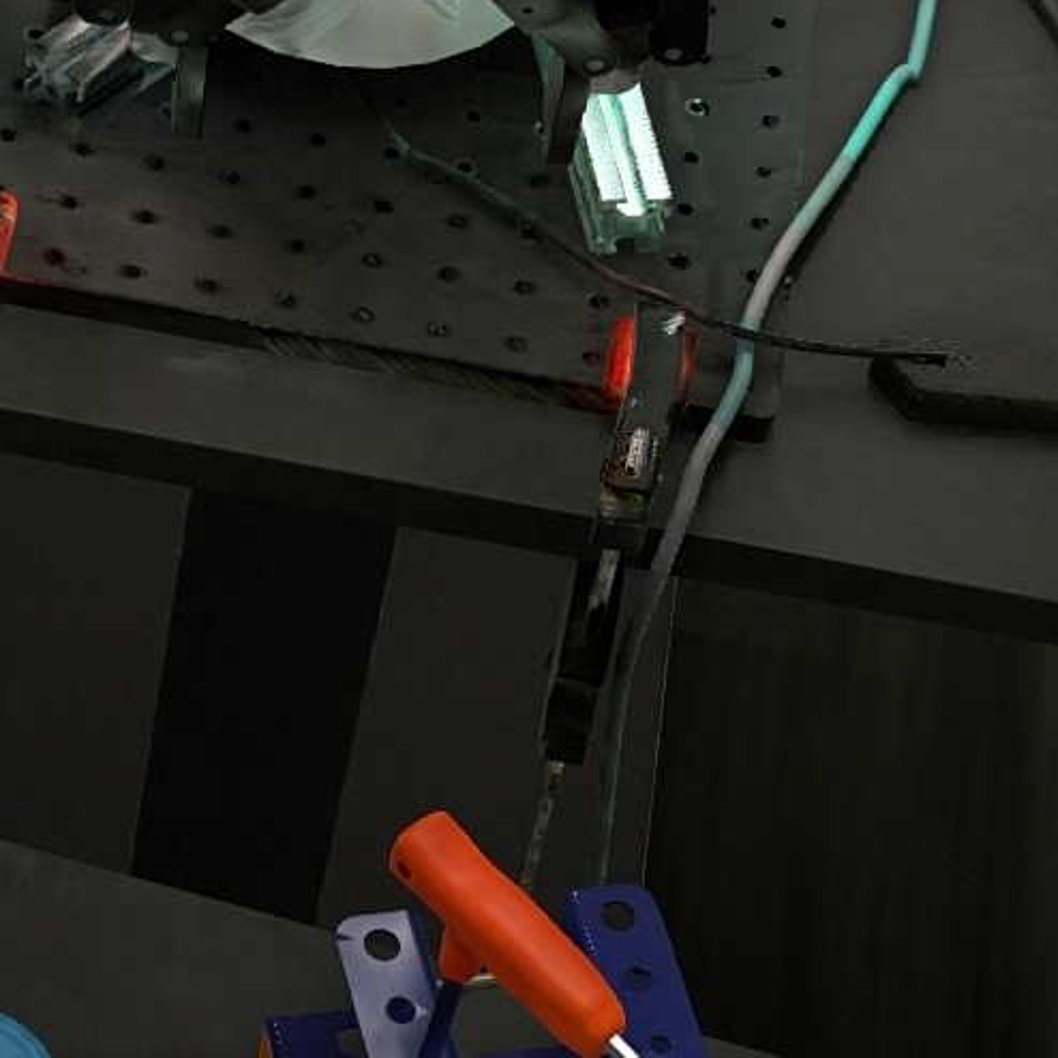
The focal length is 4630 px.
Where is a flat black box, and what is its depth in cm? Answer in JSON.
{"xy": [951, 397], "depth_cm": 152.3}
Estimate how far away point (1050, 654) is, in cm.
278.7
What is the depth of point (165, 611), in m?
2.32
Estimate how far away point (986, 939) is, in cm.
263.1
